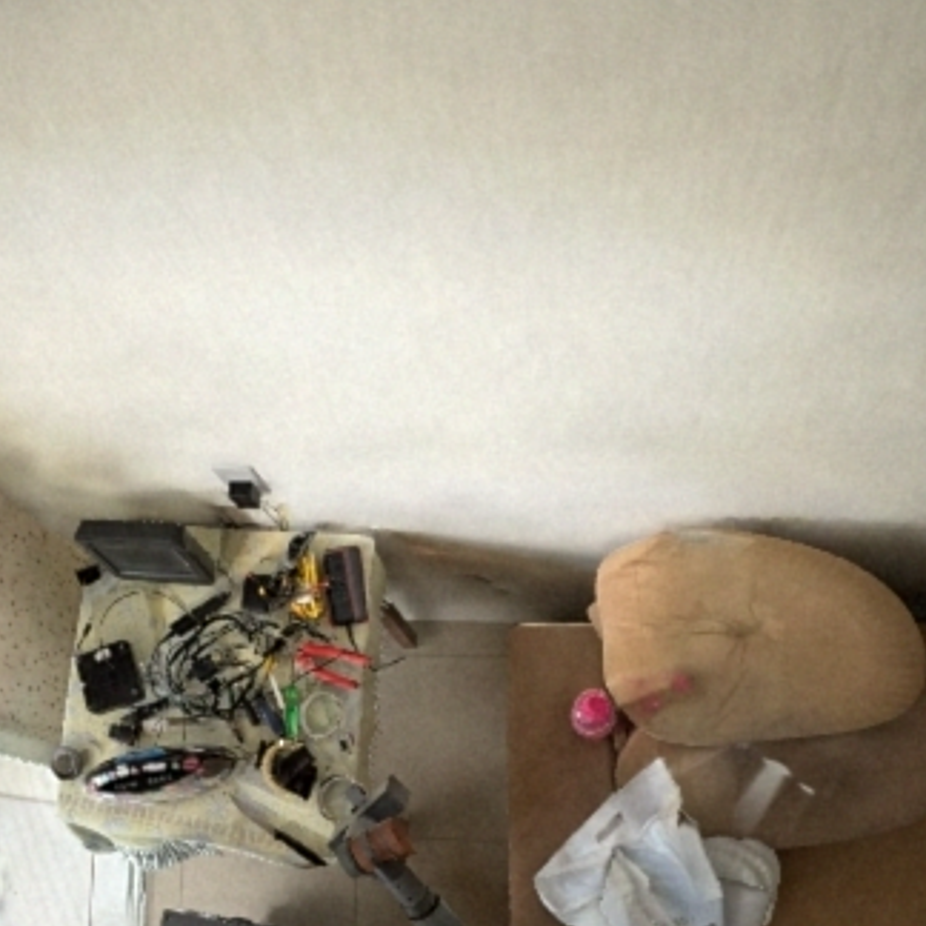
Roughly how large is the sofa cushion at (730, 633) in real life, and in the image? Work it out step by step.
Physical size: about 61.3 cm
Edge pixels: (603, 644), (914, 618)
Apparent size = sqrt((914 - 603)^2 + (644 - 618)^2) = 312 px
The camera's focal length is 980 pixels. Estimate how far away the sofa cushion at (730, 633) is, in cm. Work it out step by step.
Depth = focal length * physical size / apparent size = 980 * 61.3 / 312 = 192.5 cm
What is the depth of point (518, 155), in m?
0.917
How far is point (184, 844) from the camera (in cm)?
177.9
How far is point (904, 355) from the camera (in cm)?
127.2
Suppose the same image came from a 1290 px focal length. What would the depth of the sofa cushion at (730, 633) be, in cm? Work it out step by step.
Depth = focal length * physical size / apparent size = 1290 * 61.3 / 312 = 253.5 cm
